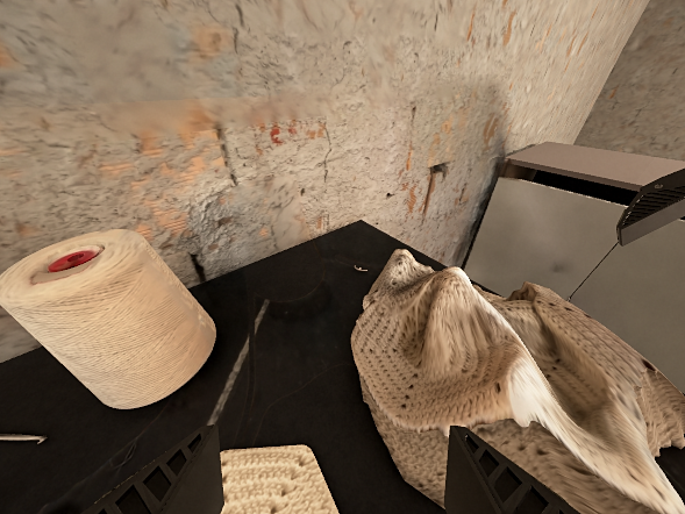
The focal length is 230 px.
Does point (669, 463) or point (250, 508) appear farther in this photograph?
point (669, 463)

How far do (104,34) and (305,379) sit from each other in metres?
0.436

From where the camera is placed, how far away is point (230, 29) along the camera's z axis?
287mm

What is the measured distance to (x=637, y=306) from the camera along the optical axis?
0.788 meters

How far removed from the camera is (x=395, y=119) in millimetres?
529

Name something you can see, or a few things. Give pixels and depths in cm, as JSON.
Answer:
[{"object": "cream cord spool", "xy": [80, 309], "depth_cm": 17.6}]

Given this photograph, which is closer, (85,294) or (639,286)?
(85,294)

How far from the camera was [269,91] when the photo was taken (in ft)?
1.133

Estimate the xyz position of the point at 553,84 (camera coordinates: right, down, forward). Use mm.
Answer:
(889, -732, 967)

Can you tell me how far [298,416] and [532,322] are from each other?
11.25 inches

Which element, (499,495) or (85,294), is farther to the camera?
(85,294)

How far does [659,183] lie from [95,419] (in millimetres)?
606

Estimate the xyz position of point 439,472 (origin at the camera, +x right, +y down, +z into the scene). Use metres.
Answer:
(0.079, 0.178, 0.197)

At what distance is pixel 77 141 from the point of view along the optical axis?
254 millimetres

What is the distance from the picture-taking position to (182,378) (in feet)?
0.842

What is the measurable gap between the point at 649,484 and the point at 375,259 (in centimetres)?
36.5

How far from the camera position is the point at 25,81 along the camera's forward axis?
0.708ft

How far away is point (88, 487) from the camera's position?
0.211 m
